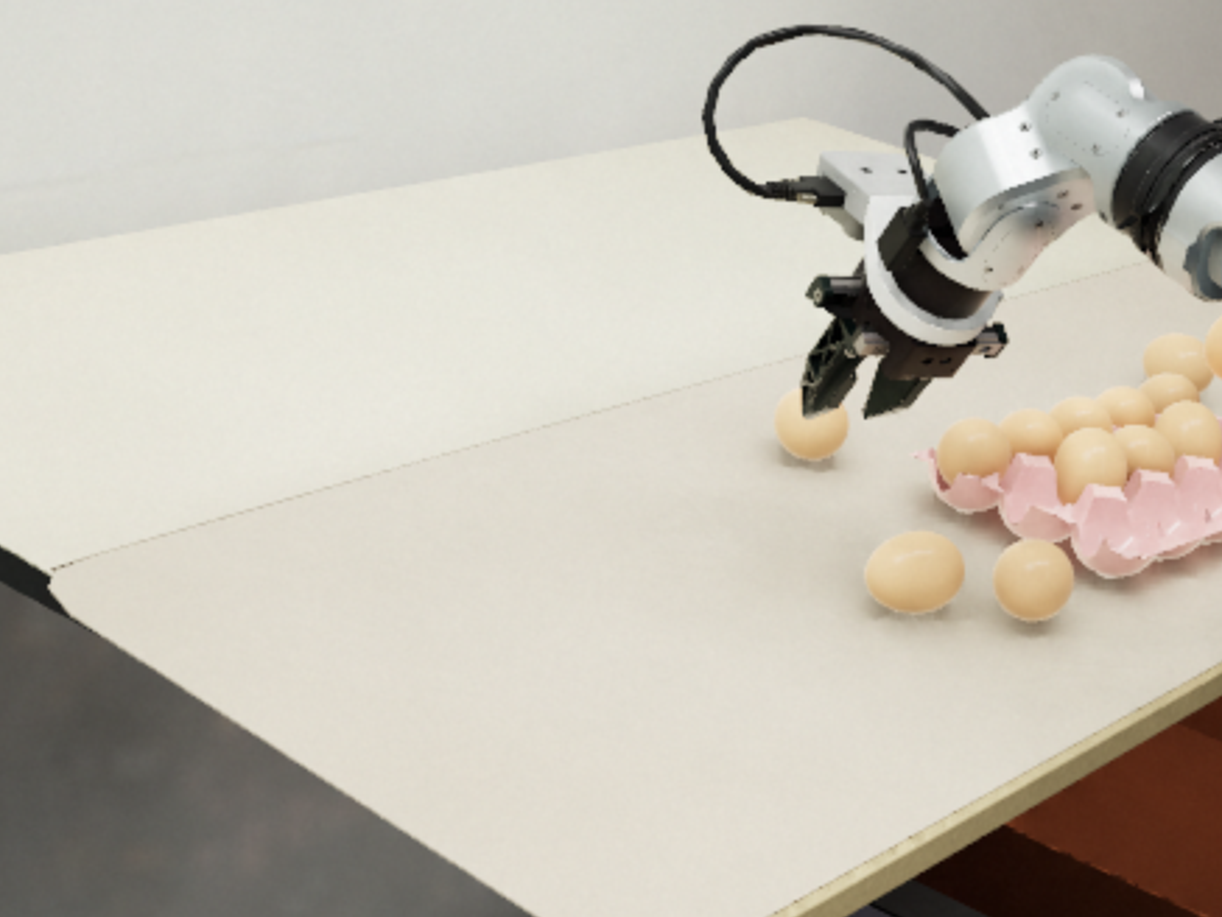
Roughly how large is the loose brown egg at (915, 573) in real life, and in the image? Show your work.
Actual size ≈ 4.8 cm
Edges: (864, 573), (964, 573)
Apparent size = 964 - 864 = 100 px
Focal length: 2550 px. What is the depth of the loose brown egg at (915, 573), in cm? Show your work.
Depth = focal length × actual size / apparent size = 2550 × 4.8 / 100 = 122.4 cm
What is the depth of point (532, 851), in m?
0.951
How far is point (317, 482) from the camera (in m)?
1.244
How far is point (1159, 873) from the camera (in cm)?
273.3
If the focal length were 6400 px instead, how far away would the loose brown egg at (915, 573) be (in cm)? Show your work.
Depth = focal length × actual size / apparent size = 6400 × 4.8 / 100 = 307.2 cm
